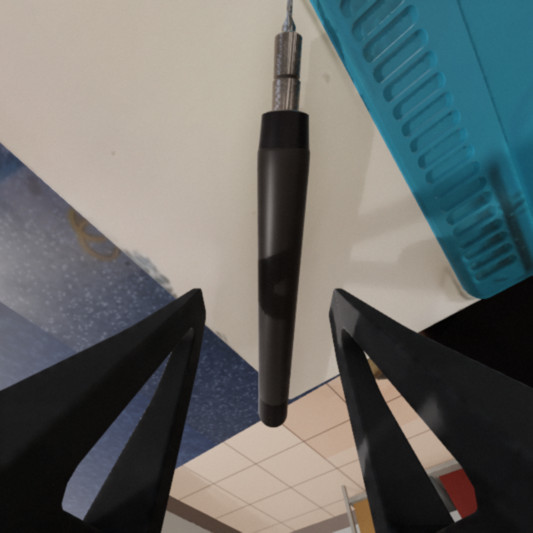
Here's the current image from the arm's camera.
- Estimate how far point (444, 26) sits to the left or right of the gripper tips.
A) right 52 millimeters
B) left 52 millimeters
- A
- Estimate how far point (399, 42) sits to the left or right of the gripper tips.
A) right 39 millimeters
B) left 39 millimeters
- A
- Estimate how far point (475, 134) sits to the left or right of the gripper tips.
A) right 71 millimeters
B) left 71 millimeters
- A
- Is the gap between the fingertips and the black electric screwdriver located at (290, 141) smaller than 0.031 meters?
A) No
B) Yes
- A
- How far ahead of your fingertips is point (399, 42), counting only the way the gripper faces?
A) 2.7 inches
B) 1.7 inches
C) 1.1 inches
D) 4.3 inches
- C
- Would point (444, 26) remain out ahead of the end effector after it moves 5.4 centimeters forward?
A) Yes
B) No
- B
